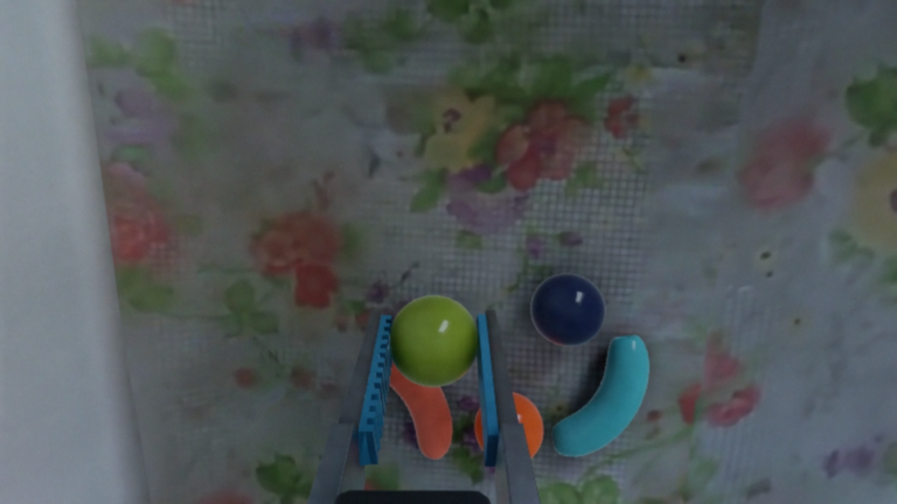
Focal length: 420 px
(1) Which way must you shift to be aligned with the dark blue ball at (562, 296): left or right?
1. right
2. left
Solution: 1. right
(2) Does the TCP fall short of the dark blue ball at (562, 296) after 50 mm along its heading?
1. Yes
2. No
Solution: 2. No
